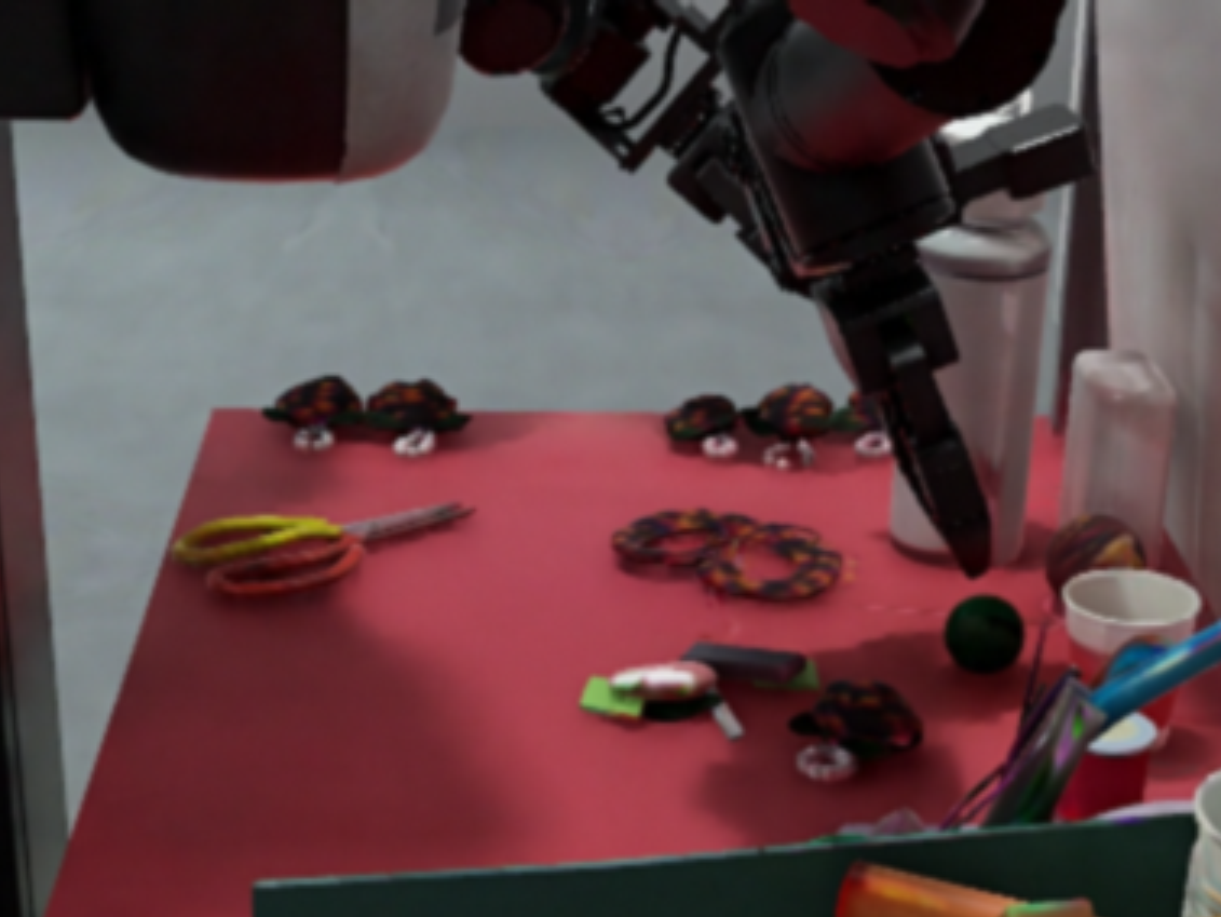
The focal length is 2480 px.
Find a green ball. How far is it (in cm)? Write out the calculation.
Position in the image: (979, 633)
Endpoints: (955, 606), (1013, 663)
Apparent size = √((1013 - 955)² + (663 - 606)²) = 81 px
Real size ≈ 4.5 cm
Depth = focal length × real size / apparent size = 2480 × 4.5 / 81 = 137.8 cm
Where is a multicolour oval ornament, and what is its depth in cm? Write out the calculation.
Position in the image: (409, 400)
Endpoints: (384, 385), (436, 438)
Apparent size = √((436 - 384)² + (438 - 385)²) = 74 px
Real size ≈ 5.2 cm
Depth = focal length × real size / apparent size = 2480 × 5.2 / 74 = 174.3 cm
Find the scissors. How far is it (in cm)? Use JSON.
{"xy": [299, 584], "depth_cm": 145.0}
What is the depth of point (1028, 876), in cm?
91.8
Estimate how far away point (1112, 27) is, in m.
1.574
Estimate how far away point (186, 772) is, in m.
1.260
